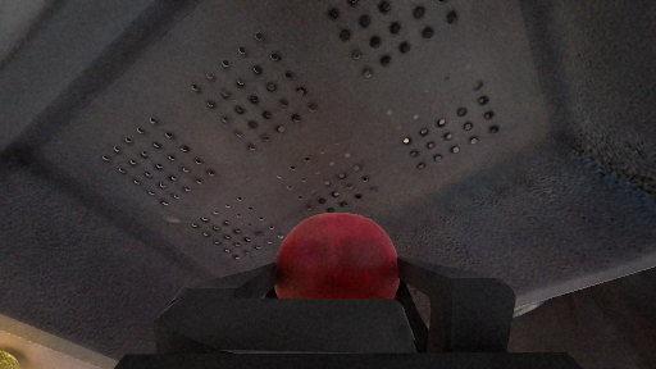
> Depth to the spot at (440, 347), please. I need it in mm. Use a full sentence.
Measured from the camera, the spot at (440, 347) is 103 millimeters away.
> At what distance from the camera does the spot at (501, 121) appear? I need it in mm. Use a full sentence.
From the look of it, the spot at (501, 121) is 200 millimeters from the camera.
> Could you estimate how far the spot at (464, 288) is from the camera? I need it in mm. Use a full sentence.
The estimated depth of the spot at (464, 288) from the camera is 94 millimeters.
